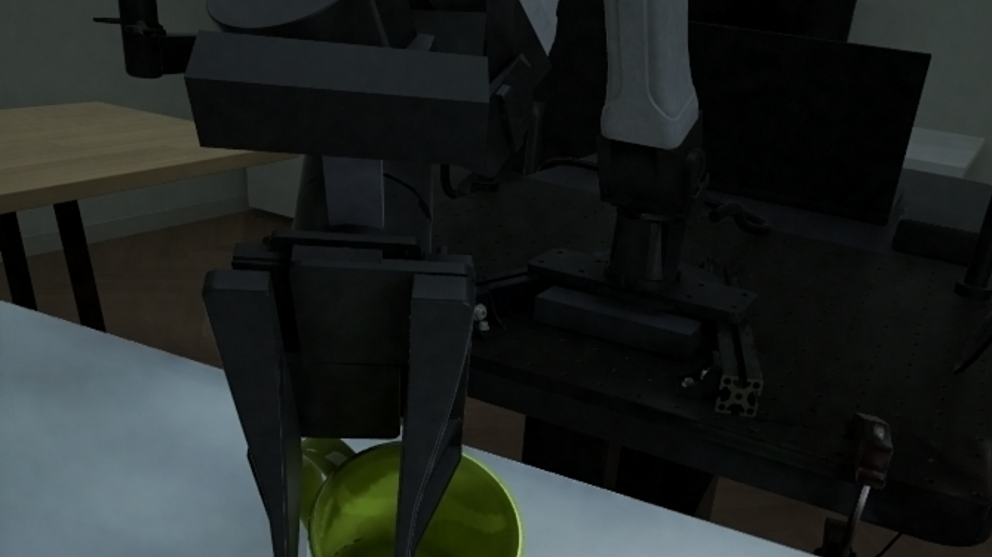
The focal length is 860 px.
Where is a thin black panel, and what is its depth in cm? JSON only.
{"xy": [804, 131], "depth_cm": 125.5}
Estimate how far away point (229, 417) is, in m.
0.615
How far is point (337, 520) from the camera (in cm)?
38.0
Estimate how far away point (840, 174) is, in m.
1.269
